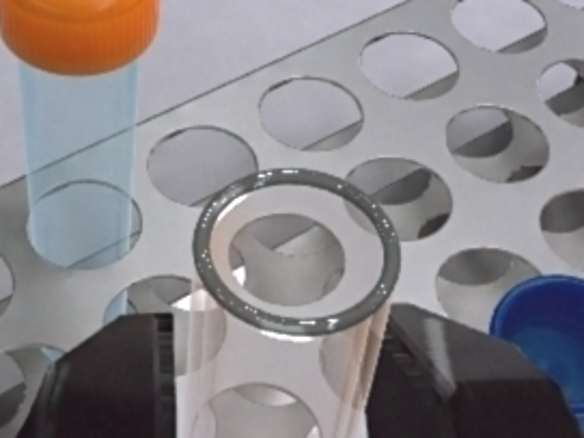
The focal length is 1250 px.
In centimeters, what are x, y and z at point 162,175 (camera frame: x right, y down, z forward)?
(-3.2, -1.1, 30.9)

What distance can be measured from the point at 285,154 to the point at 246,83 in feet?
0.060

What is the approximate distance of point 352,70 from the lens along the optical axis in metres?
0.230

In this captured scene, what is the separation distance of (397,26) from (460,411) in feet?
0.554

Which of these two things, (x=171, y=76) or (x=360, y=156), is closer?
(x=360, y=156)

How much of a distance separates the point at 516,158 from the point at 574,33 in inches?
1.20

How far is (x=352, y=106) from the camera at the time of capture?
0.330 m

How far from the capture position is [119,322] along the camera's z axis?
0.103m

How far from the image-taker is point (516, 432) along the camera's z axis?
0.075 metres

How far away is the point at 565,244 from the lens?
24.6 centimetres

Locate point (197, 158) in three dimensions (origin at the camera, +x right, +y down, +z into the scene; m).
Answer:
(-0.024, -0.015, 0.313)

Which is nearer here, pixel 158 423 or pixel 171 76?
pixel 158 423

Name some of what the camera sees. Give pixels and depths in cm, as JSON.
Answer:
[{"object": "open clear tube", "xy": [337, 259], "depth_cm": 10.0}]

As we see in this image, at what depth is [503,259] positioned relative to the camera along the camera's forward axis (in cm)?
28.0

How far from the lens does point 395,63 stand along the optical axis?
1.122ft

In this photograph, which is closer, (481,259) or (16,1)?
(16,1)

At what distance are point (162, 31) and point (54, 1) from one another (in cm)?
19.8

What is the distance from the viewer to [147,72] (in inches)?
13.05
